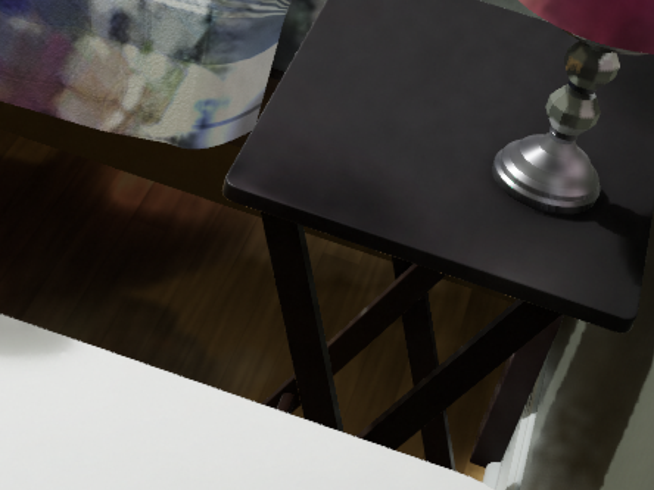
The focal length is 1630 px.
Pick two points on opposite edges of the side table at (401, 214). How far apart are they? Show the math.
Actual size ≈ 35.4 cm
Edges: (234, 163), (641, 289)
Size in pixels = sqrt((641 - 234)^2 + (289 - 163)^2) = 426 px
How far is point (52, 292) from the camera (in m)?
2.28
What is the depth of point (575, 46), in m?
1.36
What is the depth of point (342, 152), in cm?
143.4
